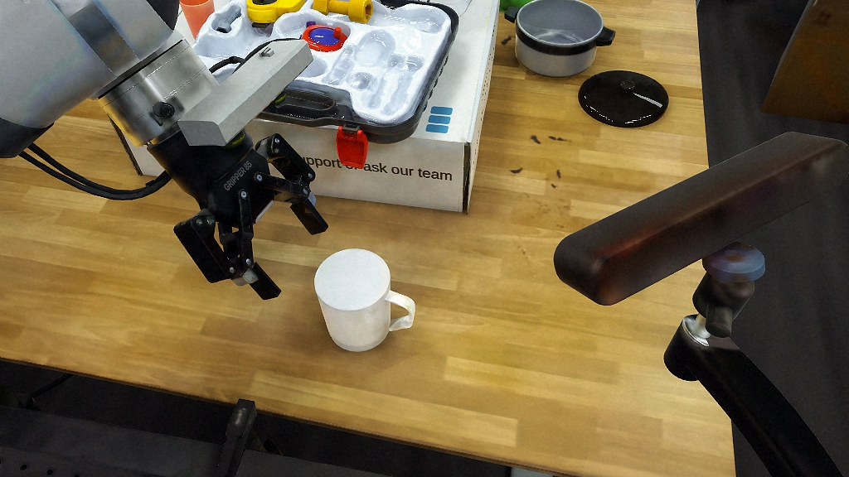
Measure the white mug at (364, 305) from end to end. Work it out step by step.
Real size ≈ 10.2 cm
Opposite edges: (335, 253), (383, 339)
Size in pixels = sqrt((383 - 335)^2 + (339 - 253)^2) = 98 px
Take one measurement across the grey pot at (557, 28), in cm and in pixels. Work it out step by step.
Real size ≈ 13.7 cm
Opposite edges: (515, 38), (614, 38)
Size in pixels = 614 - 515 = 99 px
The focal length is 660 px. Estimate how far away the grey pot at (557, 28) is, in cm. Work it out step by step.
Distance = focal length * real size / size in pixels = 660 * 13.7 / 99 = 91.3 cm
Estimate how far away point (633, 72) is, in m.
0.939
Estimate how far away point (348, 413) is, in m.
0.622
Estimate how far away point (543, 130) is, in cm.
87.7
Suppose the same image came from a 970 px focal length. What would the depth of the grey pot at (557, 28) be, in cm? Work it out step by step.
Distance = focal length * real size / size in pixels = 970 * 13.7 / 99 = 134.2 cm
